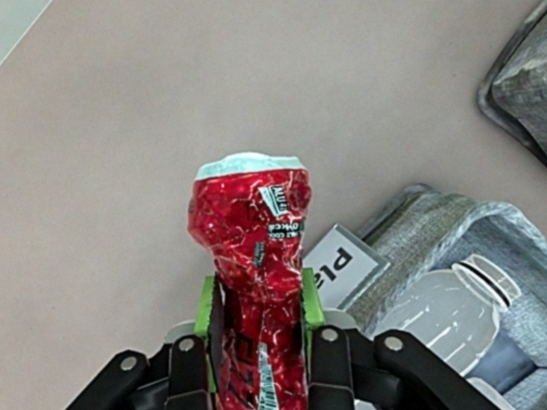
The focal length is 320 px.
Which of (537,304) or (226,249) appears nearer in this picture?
(226,249)

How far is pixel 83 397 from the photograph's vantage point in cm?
9.1

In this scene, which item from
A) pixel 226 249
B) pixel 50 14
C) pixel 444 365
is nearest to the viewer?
pixel 444 365

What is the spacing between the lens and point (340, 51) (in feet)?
0.989

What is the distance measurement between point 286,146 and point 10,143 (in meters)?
0.271

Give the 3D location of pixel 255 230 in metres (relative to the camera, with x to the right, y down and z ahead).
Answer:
(-0.008, 0.009, 0.122)

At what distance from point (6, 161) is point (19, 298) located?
0.139 meters

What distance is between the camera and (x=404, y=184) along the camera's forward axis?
0.311 m

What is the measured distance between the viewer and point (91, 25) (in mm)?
291

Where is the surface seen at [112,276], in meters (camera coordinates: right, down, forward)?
(-0.162, 0.071, 0.306)

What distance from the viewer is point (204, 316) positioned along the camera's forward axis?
4.82 inches

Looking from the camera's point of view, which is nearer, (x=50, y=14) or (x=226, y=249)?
(x=226, y=249)

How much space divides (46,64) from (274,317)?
328 millimetres

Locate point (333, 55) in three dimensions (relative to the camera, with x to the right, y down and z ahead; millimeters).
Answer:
(51, -136, 301)

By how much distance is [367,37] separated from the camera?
0.302 metres

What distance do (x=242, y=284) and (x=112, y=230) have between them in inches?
9.03

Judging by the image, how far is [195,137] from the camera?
0.301 metres

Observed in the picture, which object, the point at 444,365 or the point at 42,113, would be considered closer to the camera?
the point at 444,365

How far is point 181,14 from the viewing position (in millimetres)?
294

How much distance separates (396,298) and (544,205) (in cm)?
20.8

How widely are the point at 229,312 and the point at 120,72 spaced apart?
0.861ft

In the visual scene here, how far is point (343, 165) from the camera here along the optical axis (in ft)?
1.009

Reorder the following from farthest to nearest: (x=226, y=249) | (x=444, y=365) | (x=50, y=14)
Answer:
(x=50, y=14) > (x=226, y=249) > (x=444, y=365)
